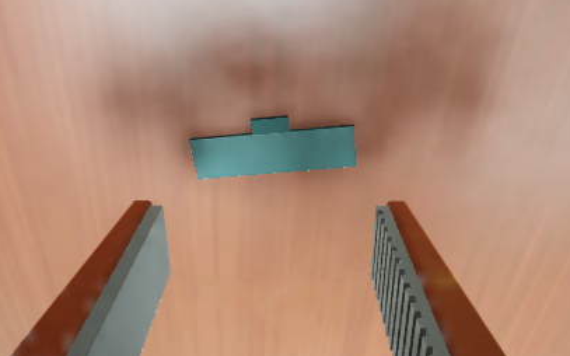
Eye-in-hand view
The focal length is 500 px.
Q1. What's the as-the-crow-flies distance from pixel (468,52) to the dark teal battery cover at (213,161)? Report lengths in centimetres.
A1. 8.6 centimetres.

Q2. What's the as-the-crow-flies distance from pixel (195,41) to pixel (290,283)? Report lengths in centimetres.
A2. 10.3 centimetres.

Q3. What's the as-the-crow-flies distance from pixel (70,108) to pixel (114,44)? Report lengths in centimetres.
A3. 2.7 centimetres.

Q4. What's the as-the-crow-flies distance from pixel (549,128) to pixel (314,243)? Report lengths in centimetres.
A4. 8.9 centimetres.

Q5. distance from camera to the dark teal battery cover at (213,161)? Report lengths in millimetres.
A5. 166 millimetres.

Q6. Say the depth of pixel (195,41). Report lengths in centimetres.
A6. 14.6 centimetres.

